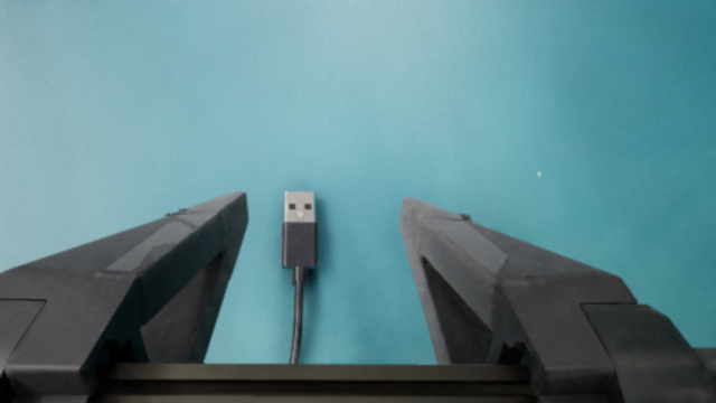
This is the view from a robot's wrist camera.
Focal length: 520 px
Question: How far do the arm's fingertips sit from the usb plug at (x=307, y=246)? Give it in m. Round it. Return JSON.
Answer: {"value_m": 0.04}

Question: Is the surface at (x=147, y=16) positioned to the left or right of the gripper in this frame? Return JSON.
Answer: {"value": "left"}

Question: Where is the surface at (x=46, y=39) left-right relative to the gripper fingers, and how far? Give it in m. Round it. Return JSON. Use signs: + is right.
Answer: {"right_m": -0.12}

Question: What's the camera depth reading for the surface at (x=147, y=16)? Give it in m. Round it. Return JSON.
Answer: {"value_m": 0.23}

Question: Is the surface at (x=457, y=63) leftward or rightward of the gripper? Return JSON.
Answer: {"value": "right"}

